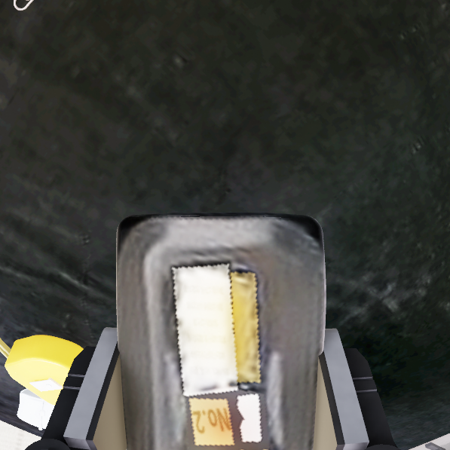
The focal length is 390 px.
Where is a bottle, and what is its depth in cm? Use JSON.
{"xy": [237, 443], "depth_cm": 8.6}
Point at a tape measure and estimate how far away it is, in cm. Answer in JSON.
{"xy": [33, 358], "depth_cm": 26.3}
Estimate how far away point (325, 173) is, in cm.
20.1
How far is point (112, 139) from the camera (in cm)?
17.9
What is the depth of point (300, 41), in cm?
15.0
